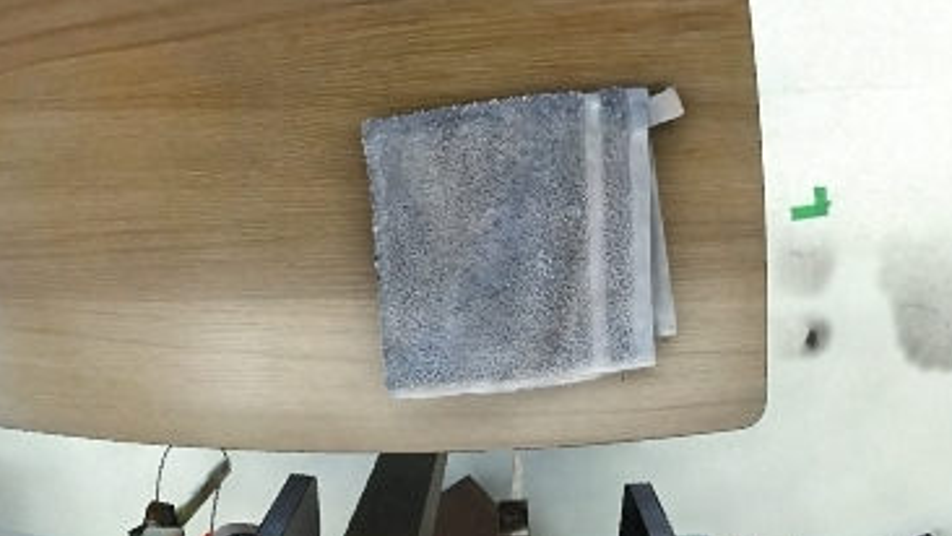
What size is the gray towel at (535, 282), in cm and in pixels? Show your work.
True span ≈ 17.5 cm
Opposite edges: (520, 96), (545, 387)
Span in pixels = √((545 − 520)² + (387 − 96)²) = 292 px
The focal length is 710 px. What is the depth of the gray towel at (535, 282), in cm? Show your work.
Depth = focal length × true span ÷ span in pixels = 710 × 17.5 ÷ 292 = 42.6 cm
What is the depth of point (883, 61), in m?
1.11
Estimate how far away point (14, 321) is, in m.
0.45
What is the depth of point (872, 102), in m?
1.11
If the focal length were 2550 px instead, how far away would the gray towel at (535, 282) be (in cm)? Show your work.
Depth = focal length × true span ÷ span in pixels = 2550 × 17.5 ÷ 292 = 152.8 cm
